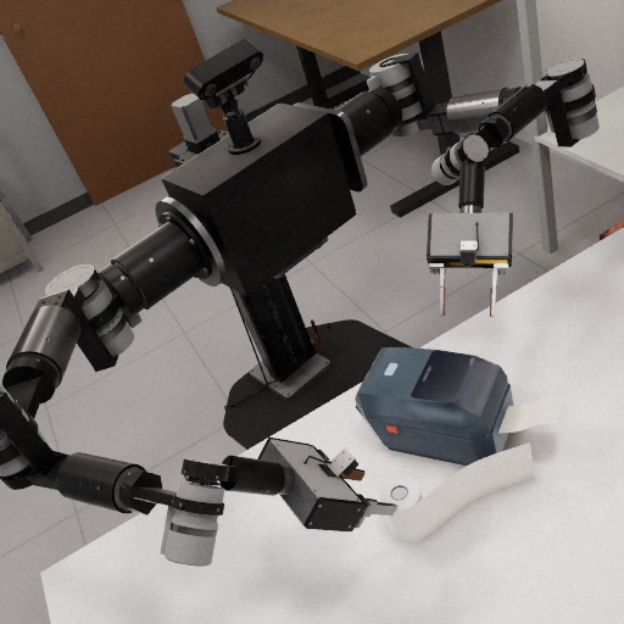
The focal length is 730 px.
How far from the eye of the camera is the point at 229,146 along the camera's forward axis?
1481 millimetres

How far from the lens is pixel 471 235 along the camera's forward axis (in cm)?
123.8

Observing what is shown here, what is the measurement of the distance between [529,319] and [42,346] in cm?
88.2

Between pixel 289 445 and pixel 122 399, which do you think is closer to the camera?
pixel 289 445

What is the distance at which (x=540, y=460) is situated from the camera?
1.154 metres

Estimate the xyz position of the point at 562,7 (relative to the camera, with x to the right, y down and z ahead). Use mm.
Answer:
(927, -1125, 2689)

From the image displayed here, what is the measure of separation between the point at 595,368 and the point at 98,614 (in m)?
0.927

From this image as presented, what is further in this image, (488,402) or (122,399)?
(122,399)

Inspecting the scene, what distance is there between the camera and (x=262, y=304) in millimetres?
1926

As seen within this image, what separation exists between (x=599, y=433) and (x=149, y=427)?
175.4 centimetres

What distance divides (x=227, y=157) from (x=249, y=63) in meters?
0.190

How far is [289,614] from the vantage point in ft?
3.521

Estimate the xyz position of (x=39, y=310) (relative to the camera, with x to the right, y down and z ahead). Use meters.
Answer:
(-0.453, -0.003, 1.209)

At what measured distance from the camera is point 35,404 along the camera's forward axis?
106.6 cm

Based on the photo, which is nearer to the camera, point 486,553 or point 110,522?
point 486,553

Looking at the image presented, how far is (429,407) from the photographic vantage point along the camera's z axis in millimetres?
1124

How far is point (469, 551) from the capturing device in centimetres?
106.9
